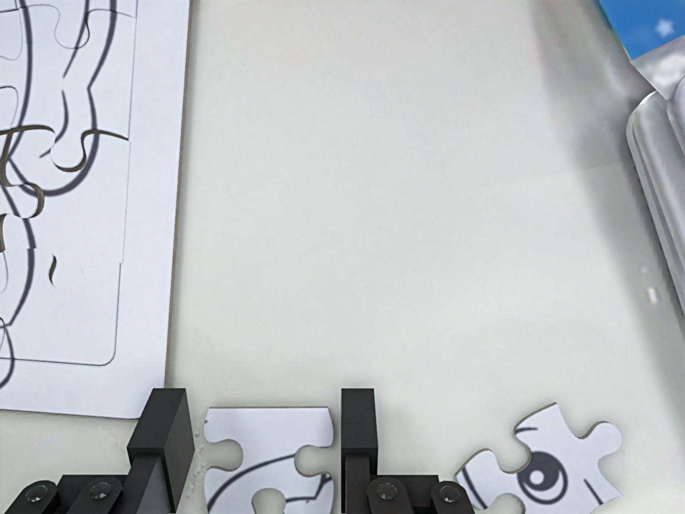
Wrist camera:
Prompt: Tell me the distance from the camera to the white eye jigsaw tile at pixel (555, 471). No need to be exact.
Response: 14 cm

Prompt: Up-down offset from the TCP line to the white eye jigsaw tile at pixel (555, 471), per the wrist camera? No need to be exact.
Response: Down by 2 cm

Prompt: I need to line up with the white eye jigsaw tile at pixel (555, 471). How far sideways? No need to be exact.
Response: Right by 7 cm

Prompt: How long is a straight line from the fingertips to the point at (108, 158)? No need to be exact.
Response: 7 cm

Prompt: Please estimate how far the point at (11, 23) lies ahead of the gripper tips along its pointing axis. No need to be exact.
Response: 5 cm

